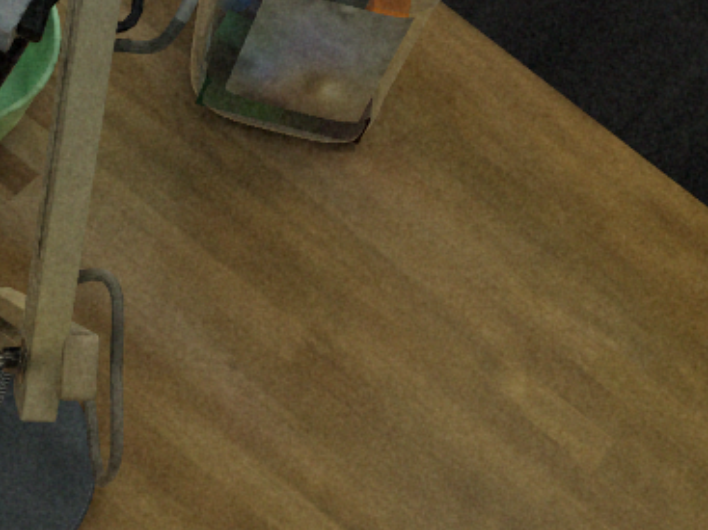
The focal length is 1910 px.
Input: Which of these is closer to the viewer: the spot at x=205, y=438 or the spot at x=531, y=145?
Output: The spot at x=205, y=438
Input: Tell me the distance between the spot at x=236, y=89 and the spot at x=205, y=438.
Output: Approximately 224 millimeters
Input: Quick one: depth of the spot at x=456, y=469?
Output: Approximately 1116 millimeters
Input: Tell me the distance between the camera and the spot at x=236, y=89.
Output: Approximately 1164 millimeters
Input: What's the range from the camera to the spot at x=105, y=197?
Output: Approximately 1139 millimeters
Input: Give me the depth of the spot at x=299, y=251.
Output: Approximately 1163 millimeters
